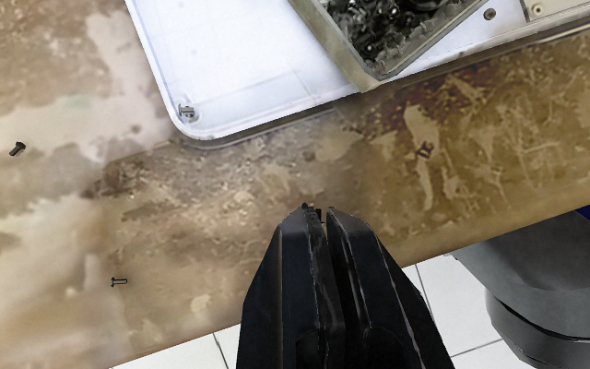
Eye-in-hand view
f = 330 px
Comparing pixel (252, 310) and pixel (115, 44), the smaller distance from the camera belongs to pixel (252, 310).
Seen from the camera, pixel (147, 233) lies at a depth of 137 mm.
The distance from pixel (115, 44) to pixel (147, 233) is 78 mm.
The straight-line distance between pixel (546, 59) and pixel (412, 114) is 60 mm.
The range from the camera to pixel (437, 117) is 136 mm.
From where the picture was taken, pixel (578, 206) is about 140 mm away.
